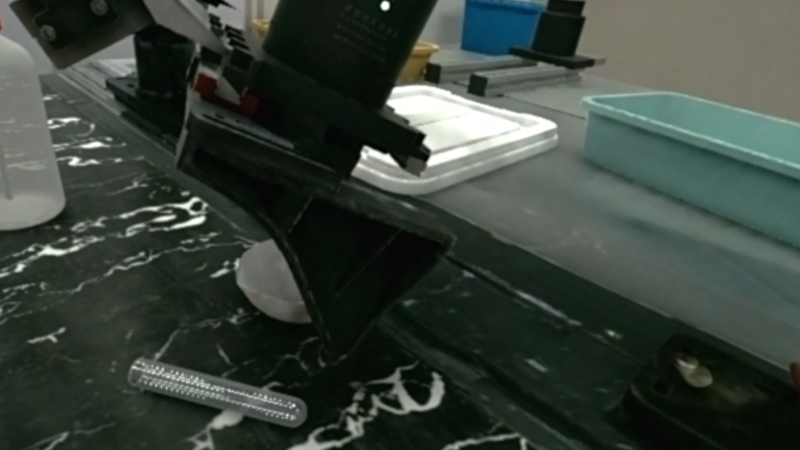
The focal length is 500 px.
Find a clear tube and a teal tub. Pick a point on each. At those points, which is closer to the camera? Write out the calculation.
Clear tube: pixel (153, 371), depth ≈ 20.7 cm
Teal tub: pixel (786, 192), depth ≈ 39.7 cm
Comparison: 20.7 < 39.7
Closer: clear tube
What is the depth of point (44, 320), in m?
0.25
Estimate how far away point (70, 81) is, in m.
0.66
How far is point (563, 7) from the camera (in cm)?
89.6
